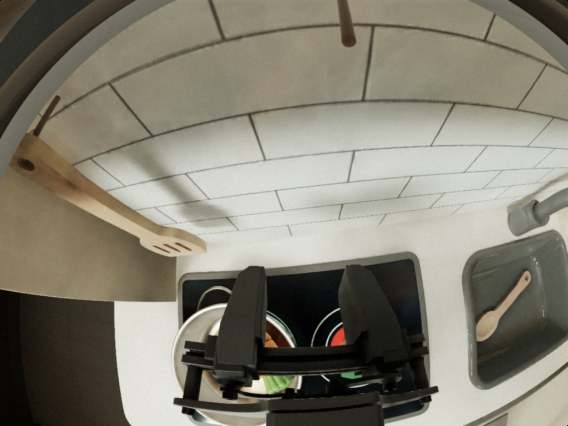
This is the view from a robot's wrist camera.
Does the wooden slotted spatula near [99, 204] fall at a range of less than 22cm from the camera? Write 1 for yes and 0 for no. 1
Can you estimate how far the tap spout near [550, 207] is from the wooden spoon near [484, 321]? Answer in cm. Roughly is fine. 18
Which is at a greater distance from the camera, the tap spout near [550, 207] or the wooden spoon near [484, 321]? wooden spoon
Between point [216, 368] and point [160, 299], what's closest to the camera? point [216, 368]
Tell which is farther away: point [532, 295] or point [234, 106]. point [532, 295]
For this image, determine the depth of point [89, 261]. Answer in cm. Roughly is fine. 14
